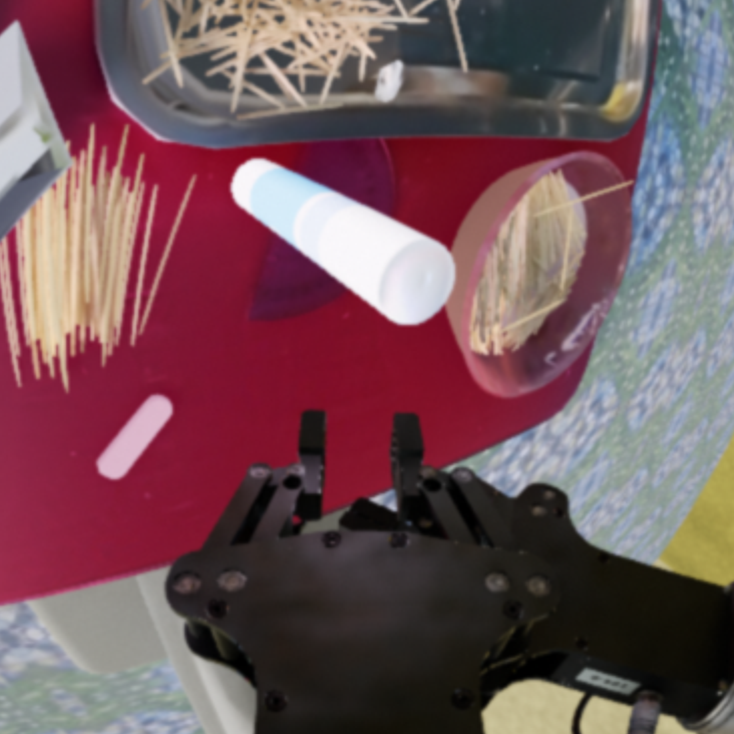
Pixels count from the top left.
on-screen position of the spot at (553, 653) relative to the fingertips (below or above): below
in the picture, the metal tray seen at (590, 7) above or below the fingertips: above
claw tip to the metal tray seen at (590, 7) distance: 265mm
